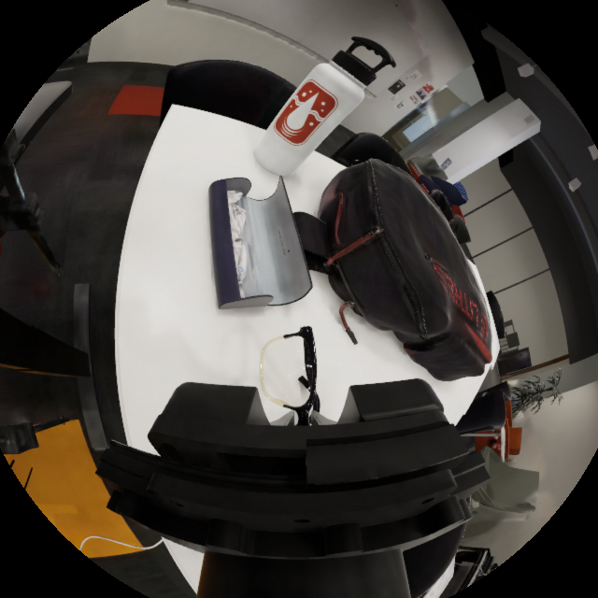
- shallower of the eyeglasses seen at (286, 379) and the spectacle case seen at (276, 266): The eyeglasses.
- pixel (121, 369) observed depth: 0.153 metres.
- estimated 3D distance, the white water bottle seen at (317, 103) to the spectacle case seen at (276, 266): 0.246 metres.
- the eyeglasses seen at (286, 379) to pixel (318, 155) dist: 0.538 metres.
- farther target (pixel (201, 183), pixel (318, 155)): Pixel (318, 155).
